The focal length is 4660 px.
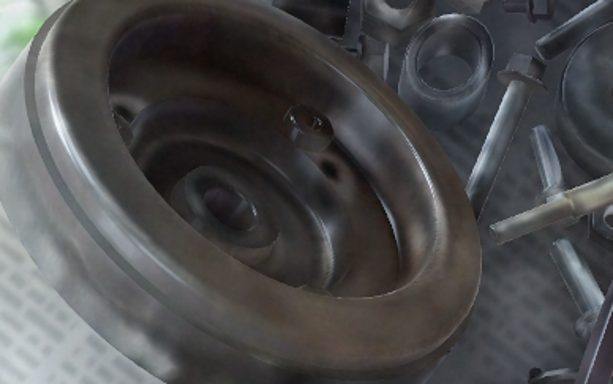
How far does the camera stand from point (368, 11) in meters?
1.063

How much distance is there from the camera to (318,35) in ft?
3.411

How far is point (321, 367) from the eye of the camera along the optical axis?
0.967 metres

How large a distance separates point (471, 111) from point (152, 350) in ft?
0.437

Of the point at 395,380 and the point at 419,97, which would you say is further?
the point at 419,97

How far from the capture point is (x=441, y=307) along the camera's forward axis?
99.2 centimetres

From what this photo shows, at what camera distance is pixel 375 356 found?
972 millimetres

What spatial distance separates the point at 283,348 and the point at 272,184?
7.7 cm

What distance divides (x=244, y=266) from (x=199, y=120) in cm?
7.2

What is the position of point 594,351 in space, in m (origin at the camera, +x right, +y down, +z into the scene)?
(0.062, 0.035, 1.009)

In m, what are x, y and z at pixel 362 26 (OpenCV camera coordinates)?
(0.013, -0.038, 1.069)

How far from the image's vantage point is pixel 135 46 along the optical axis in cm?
101.5

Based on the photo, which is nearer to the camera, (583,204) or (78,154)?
(78,154)

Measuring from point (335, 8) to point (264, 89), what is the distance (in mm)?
34

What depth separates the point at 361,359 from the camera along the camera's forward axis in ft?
3.184

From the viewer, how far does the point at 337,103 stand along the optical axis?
1035 millimetres
